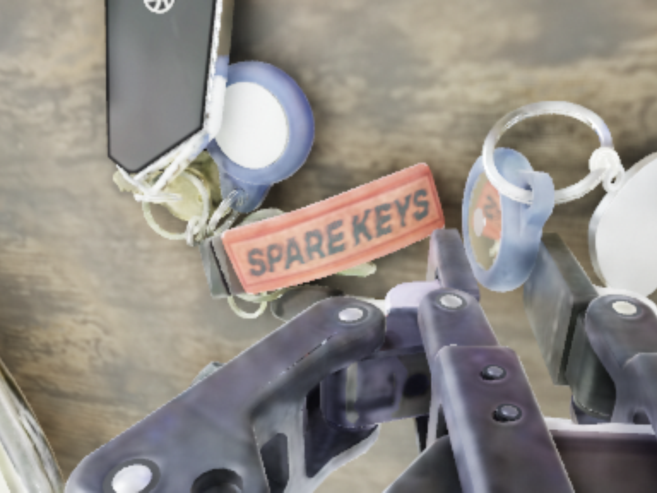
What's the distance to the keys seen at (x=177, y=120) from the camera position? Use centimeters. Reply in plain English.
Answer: Approximately 19.1 cm.
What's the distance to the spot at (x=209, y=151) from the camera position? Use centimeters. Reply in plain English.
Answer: Approximately 20.6 cm.
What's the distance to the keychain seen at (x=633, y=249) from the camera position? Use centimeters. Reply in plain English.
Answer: Approximately 15.5 cm.
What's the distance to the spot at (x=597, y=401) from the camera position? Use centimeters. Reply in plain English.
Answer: Approximately 11.8 cm.
